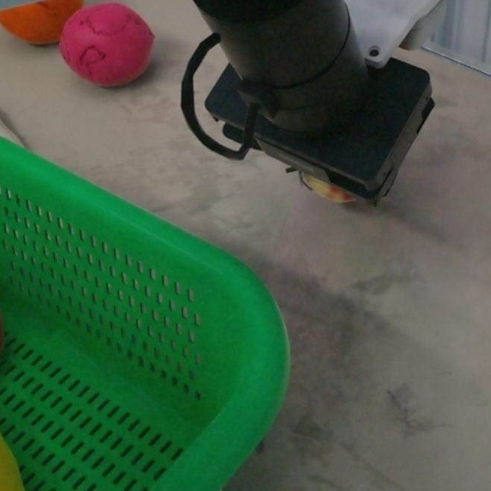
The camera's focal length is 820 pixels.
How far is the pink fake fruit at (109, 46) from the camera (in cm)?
57.1
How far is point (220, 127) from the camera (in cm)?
57.5
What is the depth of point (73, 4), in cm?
63.9
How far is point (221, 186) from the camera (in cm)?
52.9
